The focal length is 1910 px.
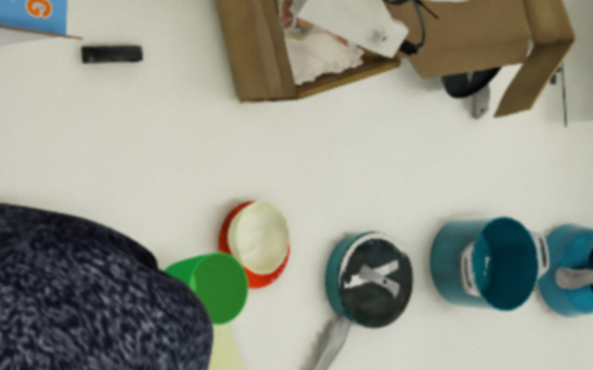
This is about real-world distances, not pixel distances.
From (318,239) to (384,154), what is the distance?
0.143m

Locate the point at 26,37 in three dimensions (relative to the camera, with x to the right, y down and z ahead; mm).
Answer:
(-266, -145, 1878)

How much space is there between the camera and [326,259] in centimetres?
224.3

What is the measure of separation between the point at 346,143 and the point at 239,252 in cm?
23.2

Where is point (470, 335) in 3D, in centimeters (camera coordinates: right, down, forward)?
(21.6, 18.6, 237.6)

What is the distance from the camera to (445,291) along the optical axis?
2321 millimetres

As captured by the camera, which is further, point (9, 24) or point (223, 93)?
point (223, 93)

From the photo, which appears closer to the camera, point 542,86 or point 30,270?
point 30,270

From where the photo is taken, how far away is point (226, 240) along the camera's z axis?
7.056ft

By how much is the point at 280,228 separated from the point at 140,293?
0.307 m

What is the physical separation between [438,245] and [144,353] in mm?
548

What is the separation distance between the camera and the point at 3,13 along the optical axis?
5.908 ft

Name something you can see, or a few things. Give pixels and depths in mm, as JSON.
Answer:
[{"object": "small cream bowl", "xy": [260, 225], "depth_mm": 2174}, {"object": "teal pot", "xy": [484, 260], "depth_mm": 2391}]

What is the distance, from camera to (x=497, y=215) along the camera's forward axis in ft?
7.902

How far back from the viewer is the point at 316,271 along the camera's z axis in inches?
87.93

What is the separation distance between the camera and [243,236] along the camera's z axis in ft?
7.096

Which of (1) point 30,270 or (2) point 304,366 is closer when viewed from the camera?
(1) point 30,270

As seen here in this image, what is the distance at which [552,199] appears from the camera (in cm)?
246.7
